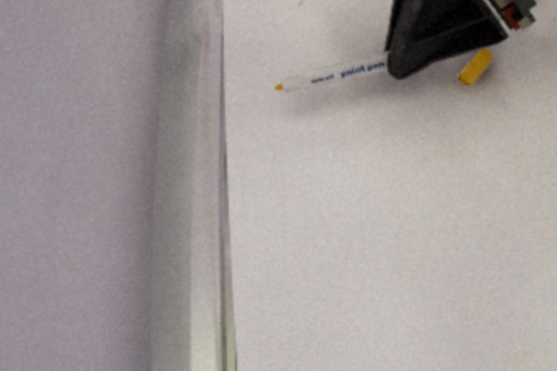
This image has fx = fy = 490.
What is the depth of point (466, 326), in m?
0.243
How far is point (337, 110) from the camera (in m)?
0.345
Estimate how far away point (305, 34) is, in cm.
39.7
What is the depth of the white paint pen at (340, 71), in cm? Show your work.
True size ≈ 7.6 cm
Opposite edges: (274, 88), (387, 60)
Size in the image = √((387 − 274)² + (88 − 60)²) = 116 px
Distance = focal length × true size / size in the image = 490 × 7.6 / 116 = 32.1 cm
